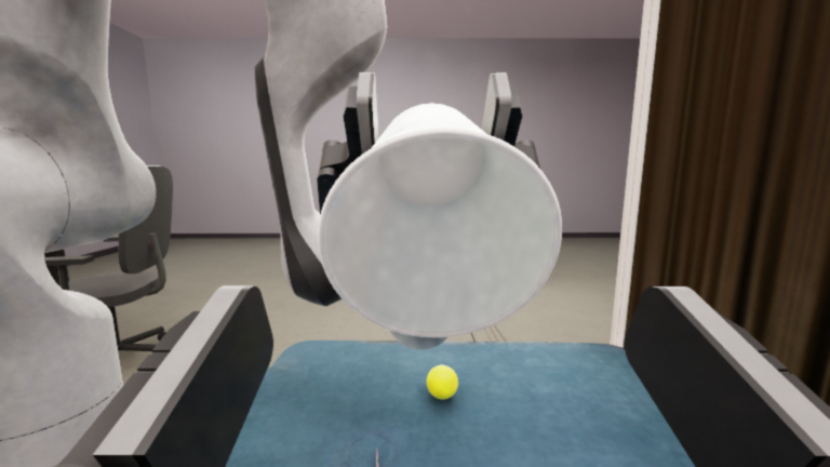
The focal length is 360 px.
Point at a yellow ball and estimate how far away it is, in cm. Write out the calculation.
Location: (445, 381)
Opposite edges: (442, 365), (442, 398)
Apparent span = 398 - 365 = 33 px
Physical span ≈ 4.8 cm
Distance = focal length * physical span / apparent span = 360 * 4.8 / 33 = 52.4 cm
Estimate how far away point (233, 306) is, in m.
0.07
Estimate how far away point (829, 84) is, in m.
0.72
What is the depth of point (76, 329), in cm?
31.1
